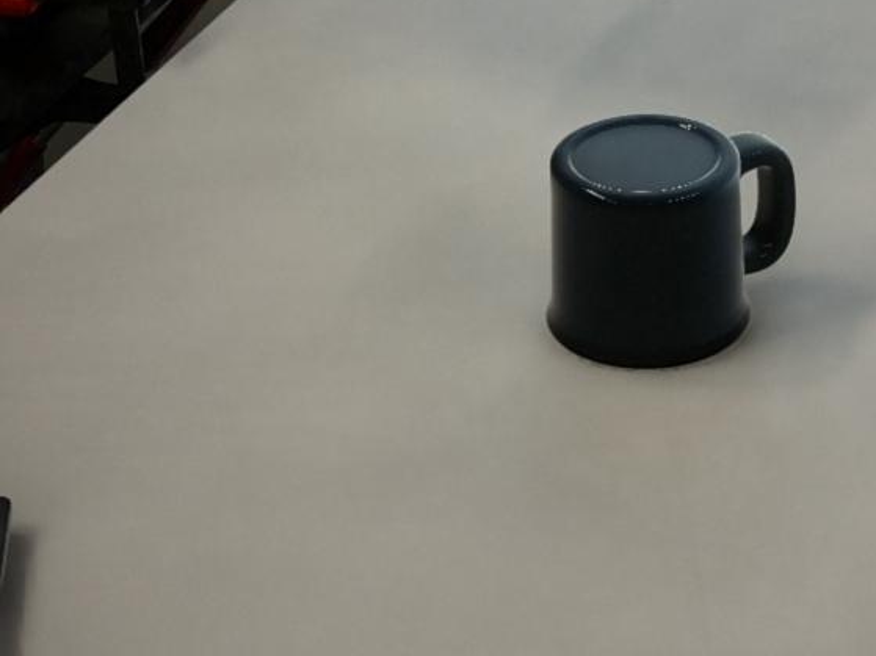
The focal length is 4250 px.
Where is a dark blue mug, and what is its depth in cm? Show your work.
Position in the image: (663, 306)
Edge pixels: (667, 367), (675, 115)
Apparent size = √((675 − 667)² + (367 − 115)²) = 252 px
True size ≈ 13.0 cm
Depth = focal length × true size / apparent size = 4250 × 13.0 / 252 = 219.2 cm
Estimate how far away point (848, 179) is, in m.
2.28
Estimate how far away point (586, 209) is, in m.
2.08
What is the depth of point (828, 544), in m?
1.97
